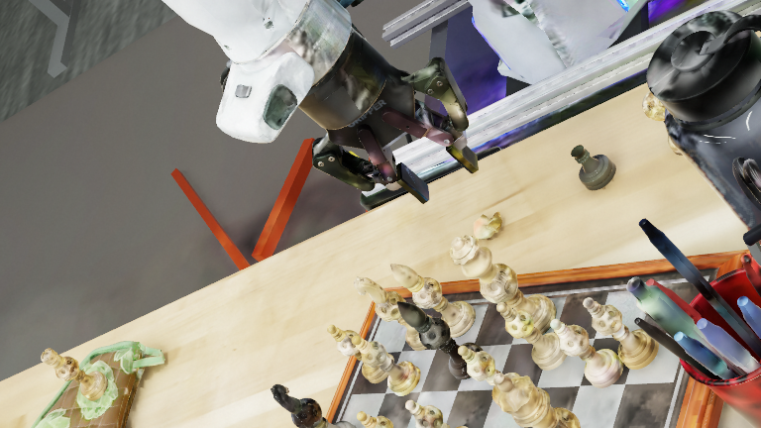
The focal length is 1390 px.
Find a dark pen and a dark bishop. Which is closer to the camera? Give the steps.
Dark pen: pixel (651, 234), depth ~ 85.1 cm
Dark bishop: pixel (440, 330), depth ~ 105.5 cm
Compare the depths: 85.1 < 105.5
Closer: dark pen
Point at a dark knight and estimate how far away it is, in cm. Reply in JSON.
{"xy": [304, 407], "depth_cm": 110.0}
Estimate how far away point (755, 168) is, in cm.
78.9
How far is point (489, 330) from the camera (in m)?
1.100
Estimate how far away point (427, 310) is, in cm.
116.5
